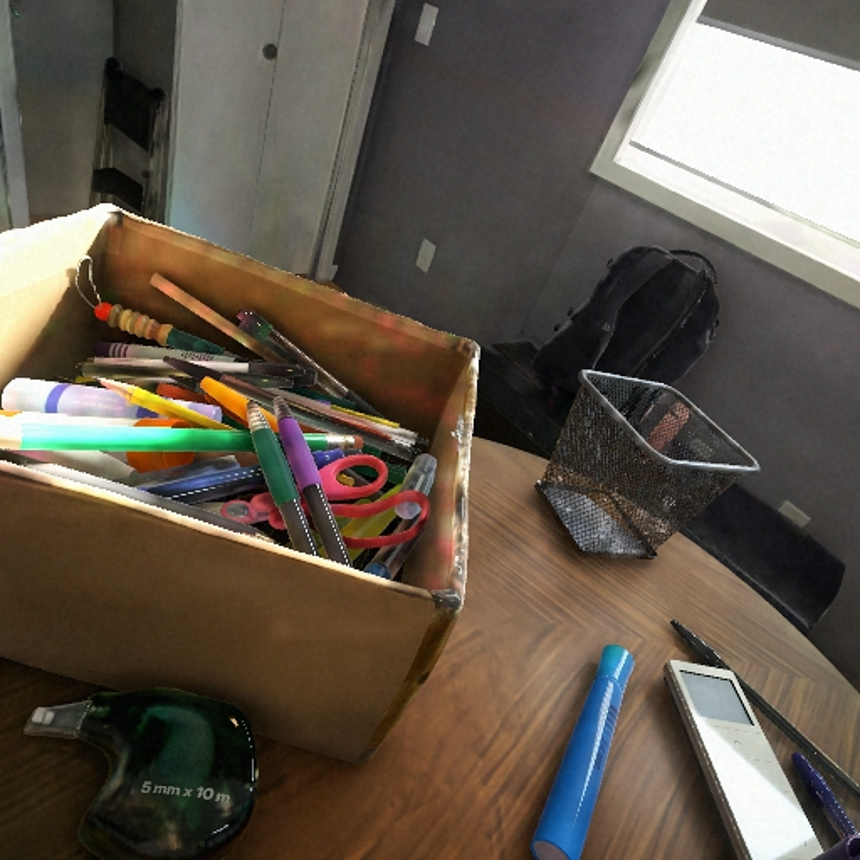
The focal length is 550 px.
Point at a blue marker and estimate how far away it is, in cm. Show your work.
Pixel: (570, 797)
Opposite edges: (561, 764), (600, 777)
Span in the image = sqrt((600 - 561)^2 + (777 - 764)^2) = 41 px
True span ≈ 1.7 cm
Depth = focal length * true span / span in the image = 550 * 1.7 / 41 = 22.8 cm
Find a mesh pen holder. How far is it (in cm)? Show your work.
Pixel: (566, 523)
Opposite edges: (554, 517), (691, 403)
Span in the image = sqrt((691 - 554)^2 + (517 - 403)^2) = 178 px
True span ≈ 13.0 cm
Depth = focal length * true span / span in the image = 550 * 13.0 / 178 = 40.2 cm
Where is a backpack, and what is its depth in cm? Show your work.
Pixel: (660, 328)
Opposite edges: (593, 292), (688, 370)
Span in the image = sqrt((688 - 593)^2 + (370 - 292)^2) = 123 px
True span ≈ 37.6 cm
Depth = focal length * true span / span in the image = 550 * 37.6 / 123 = 168.1 cm
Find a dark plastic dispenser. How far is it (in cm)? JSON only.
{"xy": [158, 788], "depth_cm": 18.0}
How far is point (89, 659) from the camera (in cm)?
20.5
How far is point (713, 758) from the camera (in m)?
0.27
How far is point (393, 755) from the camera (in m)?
0.23
